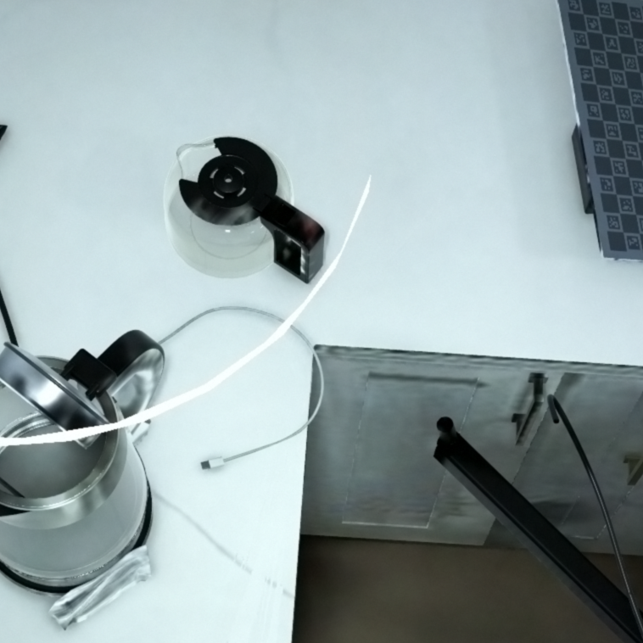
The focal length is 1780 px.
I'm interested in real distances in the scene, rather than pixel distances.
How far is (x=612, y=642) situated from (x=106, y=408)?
1317 mm

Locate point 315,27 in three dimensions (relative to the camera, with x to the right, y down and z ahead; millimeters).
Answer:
(-7, -307, 1859)

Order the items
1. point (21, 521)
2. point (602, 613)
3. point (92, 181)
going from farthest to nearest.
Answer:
point (92, 181) → point (21, 521) → point (602, 613)

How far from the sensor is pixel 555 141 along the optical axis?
1.820 m

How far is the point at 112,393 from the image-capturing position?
1.488 m

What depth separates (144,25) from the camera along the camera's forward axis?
1852 millimetres

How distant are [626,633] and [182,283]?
2.414ft

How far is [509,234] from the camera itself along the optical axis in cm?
177.8

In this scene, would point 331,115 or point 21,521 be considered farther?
point 331,115

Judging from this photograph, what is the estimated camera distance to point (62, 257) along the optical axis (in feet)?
5.745

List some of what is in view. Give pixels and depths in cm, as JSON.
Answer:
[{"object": "charging cable", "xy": [220, 463], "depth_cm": 167.2}, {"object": "glass carafe", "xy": [238, 225], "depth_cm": 167.4}, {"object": "clear bag", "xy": [75, 607], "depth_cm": 160.4}]

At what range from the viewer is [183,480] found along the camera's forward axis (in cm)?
167.1

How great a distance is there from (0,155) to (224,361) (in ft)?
1.033

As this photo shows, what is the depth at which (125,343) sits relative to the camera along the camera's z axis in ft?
4.896

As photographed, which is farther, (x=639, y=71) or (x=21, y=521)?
(x=639, y=71)

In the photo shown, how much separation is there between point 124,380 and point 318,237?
268 millimetres

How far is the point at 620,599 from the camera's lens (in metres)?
1.137

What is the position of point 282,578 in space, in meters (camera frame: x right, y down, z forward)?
(-0.036, 0.236, 1.640)
